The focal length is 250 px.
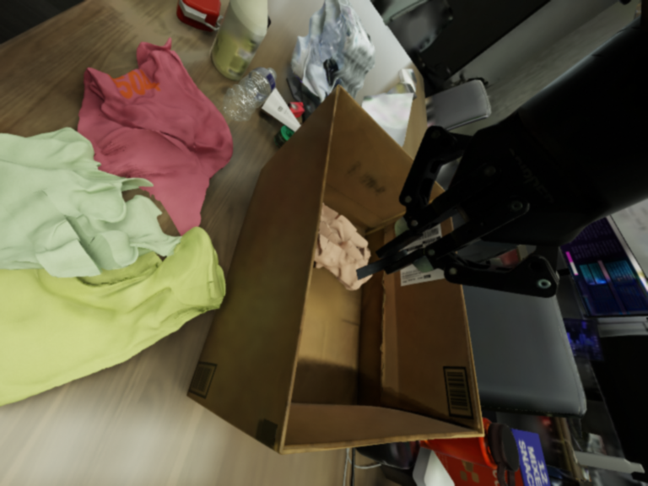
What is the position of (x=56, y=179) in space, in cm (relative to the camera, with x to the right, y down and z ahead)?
(-33.4, -8.0, 30.6)

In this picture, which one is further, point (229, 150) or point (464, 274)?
point (229, 150)

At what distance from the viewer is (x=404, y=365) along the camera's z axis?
48.3cm

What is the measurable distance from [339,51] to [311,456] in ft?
2.98

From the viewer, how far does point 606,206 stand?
0.384 feet

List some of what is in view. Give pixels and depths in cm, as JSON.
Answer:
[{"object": "pink shirt", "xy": [126, 109], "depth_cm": 39.7}, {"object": "pale green cloth", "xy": [69, 204], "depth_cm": 30.4}, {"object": "plastic water bottle", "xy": [260, 77], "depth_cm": 57.8}, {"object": "plastic bag", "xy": [323, 66], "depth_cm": 63.6}, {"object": "yellow container", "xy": [225, 54], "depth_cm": 54.4}]

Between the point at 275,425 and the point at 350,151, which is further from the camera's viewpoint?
the point at 350,151

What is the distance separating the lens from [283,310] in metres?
0.25

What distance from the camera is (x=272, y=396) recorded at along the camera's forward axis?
207 mm

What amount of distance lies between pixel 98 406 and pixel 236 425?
210 mm

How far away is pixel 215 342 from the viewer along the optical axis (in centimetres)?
36.0

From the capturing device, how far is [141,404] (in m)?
0.33

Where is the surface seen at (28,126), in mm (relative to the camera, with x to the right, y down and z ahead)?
(-405, -160, 336)

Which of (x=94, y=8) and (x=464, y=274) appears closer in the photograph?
(x=464, y=274)

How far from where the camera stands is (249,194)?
0.54 m

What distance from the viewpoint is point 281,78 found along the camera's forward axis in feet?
2.40

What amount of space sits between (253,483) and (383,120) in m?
1.10

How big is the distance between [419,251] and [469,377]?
1.114 ft
